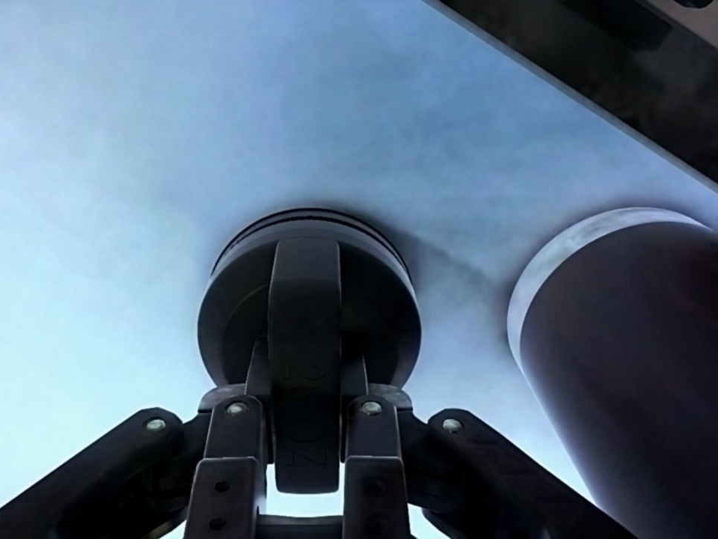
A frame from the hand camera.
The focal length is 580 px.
(1) Which one is more in the foreground, the spot at <232, 508> or the spot at <323, 448>?
Solution: The spot at <232, 508>
(2) Which one is more in the foreground, the spot at <502, 416> or the spot at <531, 284>?
Solution: The spot at <531, 284>
(3) Need depth of the spot at <355, 75> from the camera. [inches]
Solution: 7.6 inches
(4) distance the spot at <339, 85> and the spot at <502, 416>
[inches]
Solution: 6.1 inches
